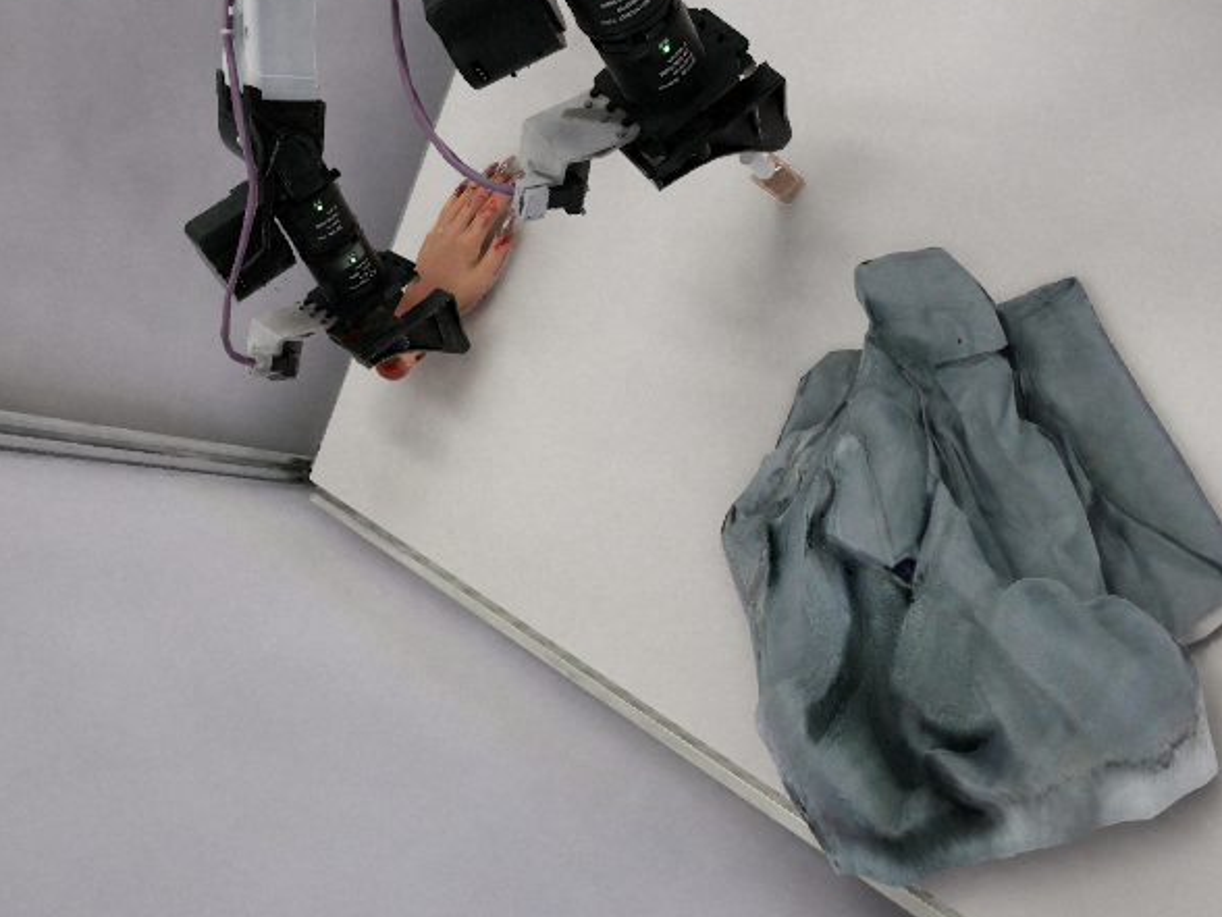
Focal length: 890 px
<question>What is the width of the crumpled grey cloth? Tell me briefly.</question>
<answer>About 28.2 centimetres across.</answer>
